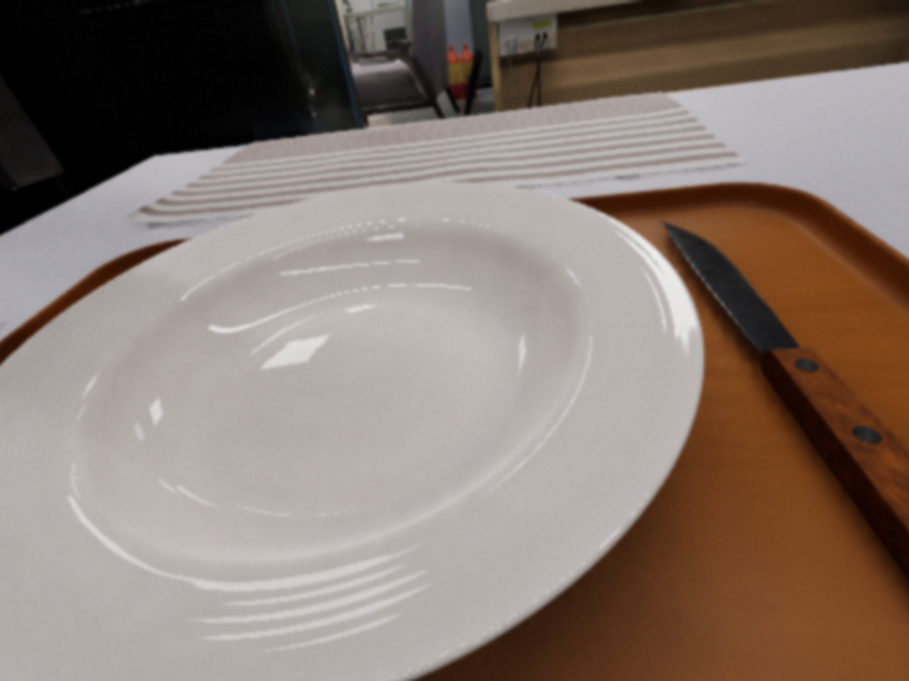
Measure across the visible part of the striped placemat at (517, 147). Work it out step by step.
Actual span ≈ 44.7 cm
Endpoints: (189, 183), (703, 127)
Span in the image = √((703 - 189)² + (183 - 127)²) = 517 px
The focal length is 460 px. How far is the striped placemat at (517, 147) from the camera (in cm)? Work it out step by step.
Depth = focal length × actual span / span in the image = 460 × 44.7 / 517 = 39.8 cm
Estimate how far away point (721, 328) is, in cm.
16.8
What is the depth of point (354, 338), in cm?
17.7
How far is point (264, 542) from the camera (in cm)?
11.0
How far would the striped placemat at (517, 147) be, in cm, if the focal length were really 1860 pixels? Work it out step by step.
Depth = focal length × actual span / span in the image = 1860 × 44.7 / 517 = 160.8 cm
